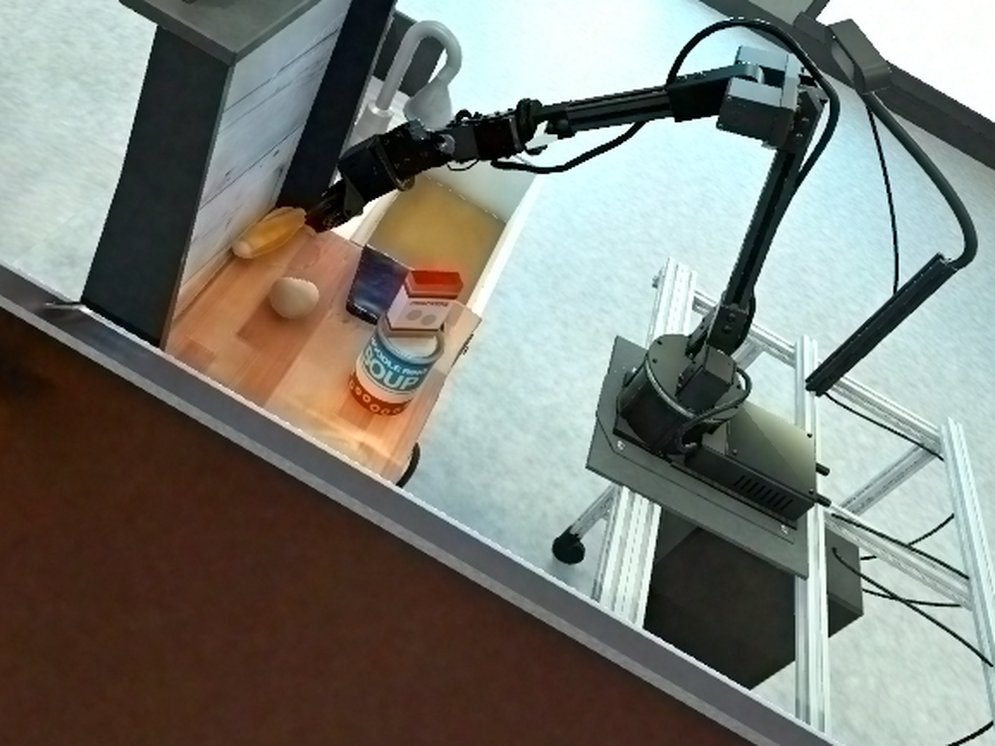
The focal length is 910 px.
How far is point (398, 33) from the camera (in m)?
1.230
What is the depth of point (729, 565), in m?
1.098
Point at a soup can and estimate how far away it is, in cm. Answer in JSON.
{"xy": [396, 359], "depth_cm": 79.8}
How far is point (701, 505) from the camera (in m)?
0.846
